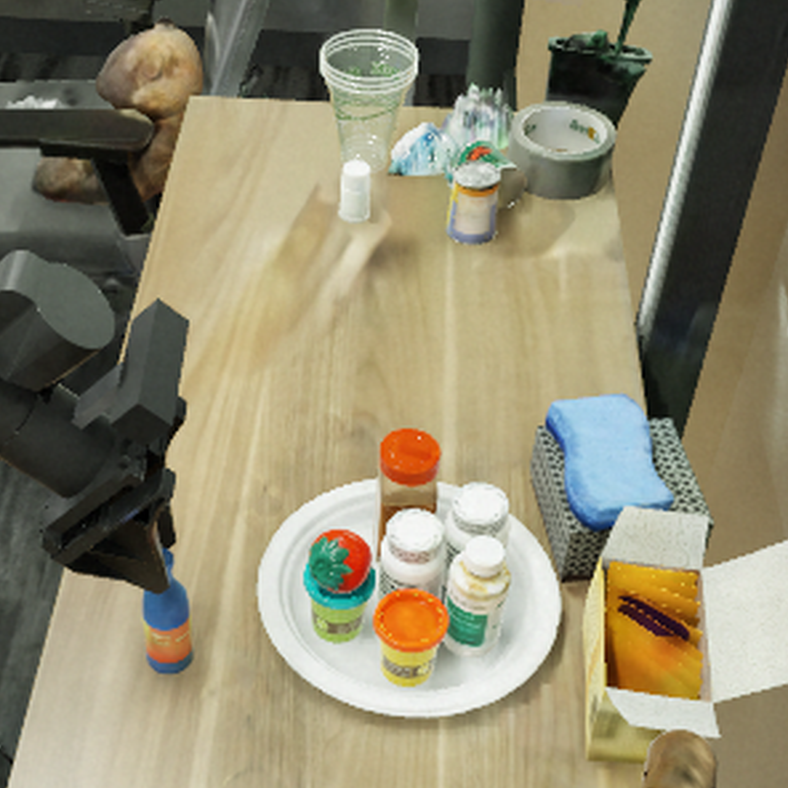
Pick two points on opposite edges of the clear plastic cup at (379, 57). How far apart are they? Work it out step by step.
True size ≈ 9.6 cm
Edges: (319, 57), (417, 57)
Apparent size = 417 - 319 = 98 px
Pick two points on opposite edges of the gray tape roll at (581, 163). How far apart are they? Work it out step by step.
True size ≈ 10.4 cm
Edges: (509, 141), (612, 161)
Apparent size = √((612 - 509)² + (161 - 141)²) = 105 px
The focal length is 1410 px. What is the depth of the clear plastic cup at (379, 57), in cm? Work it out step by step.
Depth = focal length × true size / apparent size = 1410 × 9.6 / 98 = 138.1 cm
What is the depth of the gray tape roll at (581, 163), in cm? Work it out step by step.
Depth = focal length × true size / apparent size = 1410 × 10.4 / 105 = 139.7 cm
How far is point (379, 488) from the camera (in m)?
1.023
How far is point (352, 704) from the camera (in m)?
0.953
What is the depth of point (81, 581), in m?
1.051
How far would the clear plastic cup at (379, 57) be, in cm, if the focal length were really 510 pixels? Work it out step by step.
Depth = focal length × true size / apparent size = 510 × 9.6 / 98 = 50.0 cm
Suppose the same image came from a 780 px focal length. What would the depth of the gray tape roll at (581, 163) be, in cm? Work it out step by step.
Depth = focal length × true size / apparent size = 780 × 10.4 / 105 = 77.3 cm
